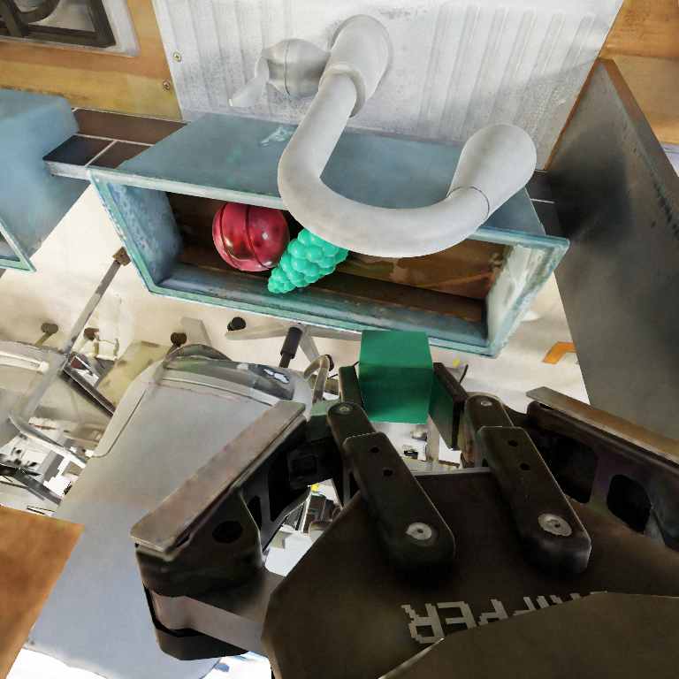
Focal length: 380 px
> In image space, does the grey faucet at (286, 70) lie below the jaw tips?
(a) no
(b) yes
a
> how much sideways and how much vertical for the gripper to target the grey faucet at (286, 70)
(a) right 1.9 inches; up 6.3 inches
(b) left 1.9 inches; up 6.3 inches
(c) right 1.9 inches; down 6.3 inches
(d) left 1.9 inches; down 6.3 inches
b
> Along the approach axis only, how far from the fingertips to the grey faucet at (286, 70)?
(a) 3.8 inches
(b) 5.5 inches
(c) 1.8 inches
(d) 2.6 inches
b
